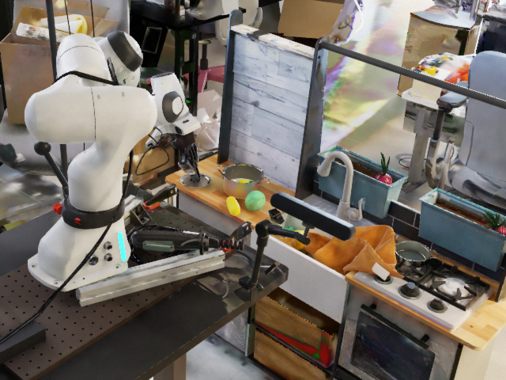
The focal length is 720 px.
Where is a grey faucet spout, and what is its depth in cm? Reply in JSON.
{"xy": [346, 191], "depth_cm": 208.9}
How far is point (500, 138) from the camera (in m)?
2.422
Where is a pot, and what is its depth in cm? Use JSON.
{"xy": [407, 254], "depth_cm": 196.5}
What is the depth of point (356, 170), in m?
2.178
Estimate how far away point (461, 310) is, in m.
1.800
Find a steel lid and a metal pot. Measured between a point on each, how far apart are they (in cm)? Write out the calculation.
Steel lid: pixel (205, 179), depth ≈ 231.1 cm
Metal pot: pixel (237, 192), depth ≈ 221.5 cm
Gap across the image ≈ 11.2 cm
Depth gap = 231.1 − 221.5 = 9.6 cm
Total distance = √(gap across the image² + depth gap²) = √(11.2² + 9.6²) = 14.8 cm
